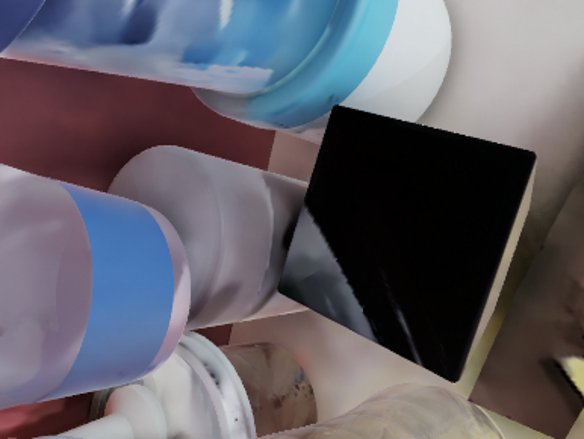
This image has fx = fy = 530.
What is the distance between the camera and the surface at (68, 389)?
approx. 149 mm
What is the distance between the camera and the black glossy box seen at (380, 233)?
approx. 156 mm
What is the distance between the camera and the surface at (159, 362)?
approx. 168 mm
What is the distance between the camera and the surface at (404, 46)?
approx. 183 mm
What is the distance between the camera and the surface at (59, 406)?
approx. 222 mm
